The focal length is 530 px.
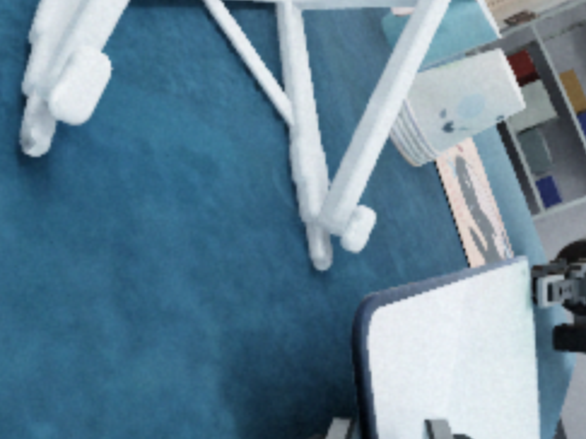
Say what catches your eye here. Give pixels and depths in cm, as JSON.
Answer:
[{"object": "folding stand", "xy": [75, 75], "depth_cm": 12.9}]

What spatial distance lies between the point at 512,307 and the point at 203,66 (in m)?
0.233

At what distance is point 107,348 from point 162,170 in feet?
0.233

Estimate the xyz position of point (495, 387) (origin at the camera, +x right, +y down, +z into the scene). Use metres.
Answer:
(0.107, 0.089, 0.259)

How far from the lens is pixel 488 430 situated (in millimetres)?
239

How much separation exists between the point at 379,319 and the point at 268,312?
0.066 metres

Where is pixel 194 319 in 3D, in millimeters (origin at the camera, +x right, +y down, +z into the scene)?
(-33, 32, 174)

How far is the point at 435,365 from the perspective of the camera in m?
0.185

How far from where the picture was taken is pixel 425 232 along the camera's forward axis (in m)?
0.386

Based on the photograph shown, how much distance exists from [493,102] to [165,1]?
0.802 feet

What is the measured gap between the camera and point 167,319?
0.541 feet

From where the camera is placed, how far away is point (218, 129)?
0.226 metres

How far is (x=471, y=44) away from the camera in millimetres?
481

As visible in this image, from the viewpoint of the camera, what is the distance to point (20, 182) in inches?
5.49

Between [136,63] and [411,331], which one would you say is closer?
[411,331]

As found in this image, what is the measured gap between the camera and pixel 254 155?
9.49 inches
